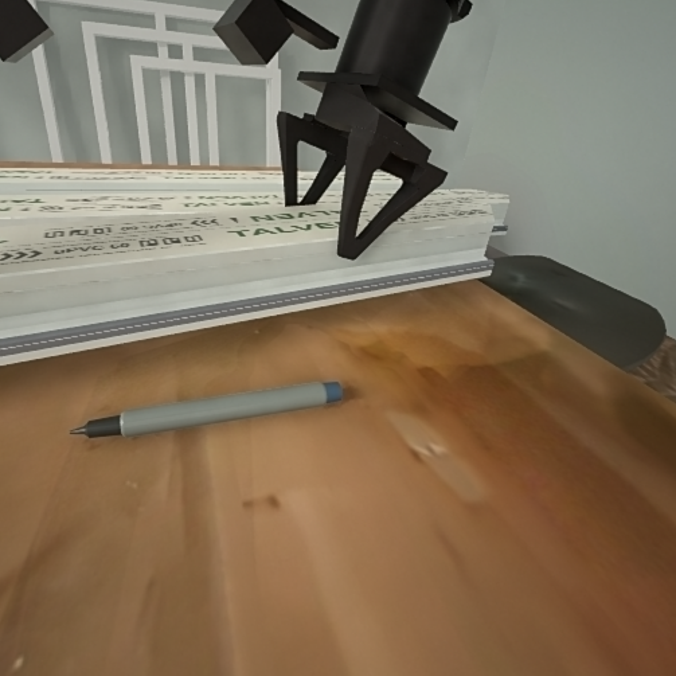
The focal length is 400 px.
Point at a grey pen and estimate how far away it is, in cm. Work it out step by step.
Location: (190, 414)
Endpoints: (70, 433), (341, 389)
Size in pixels = sqrt((341 - 70)^2 + (433 - 389)^2) = 275 px
Actual size: about 13.2 cm
Depth = focal length * actual size / size in pixels = 400 * 13.2 / 275 = 19.2 cm
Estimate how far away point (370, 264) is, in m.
0.29
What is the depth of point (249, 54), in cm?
21.9
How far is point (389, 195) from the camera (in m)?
0.52
